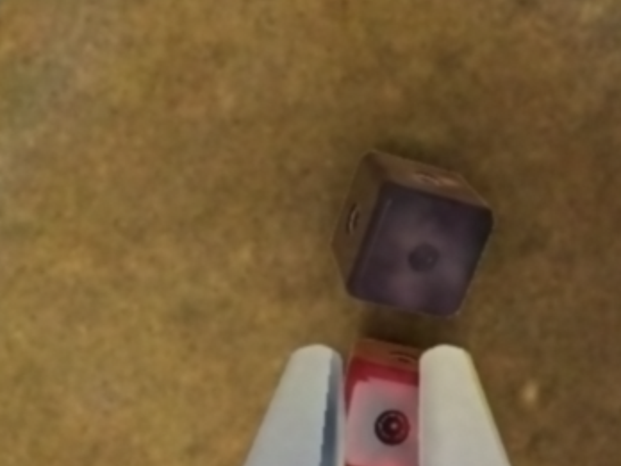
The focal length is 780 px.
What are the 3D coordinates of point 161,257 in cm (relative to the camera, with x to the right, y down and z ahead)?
(-4.9, 0.7, 27.1)

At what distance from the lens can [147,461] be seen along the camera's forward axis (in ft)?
0.92

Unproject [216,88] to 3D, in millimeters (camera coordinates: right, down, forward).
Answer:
(-31, -49, 262)

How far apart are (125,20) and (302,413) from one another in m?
0.21

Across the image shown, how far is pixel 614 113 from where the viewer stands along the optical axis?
0.814 feet

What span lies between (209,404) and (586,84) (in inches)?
6.50

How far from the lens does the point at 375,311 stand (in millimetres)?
265

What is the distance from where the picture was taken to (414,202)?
0.691 ft

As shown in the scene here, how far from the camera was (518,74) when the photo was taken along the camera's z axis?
250 millimetres

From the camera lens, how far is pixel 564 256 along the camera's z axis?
0.840 feet

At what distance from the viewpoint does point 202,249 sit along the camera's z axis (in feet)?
0.88

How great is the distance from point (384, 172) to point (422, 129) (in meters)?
0.04

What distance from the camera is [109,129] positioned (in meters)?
0.27

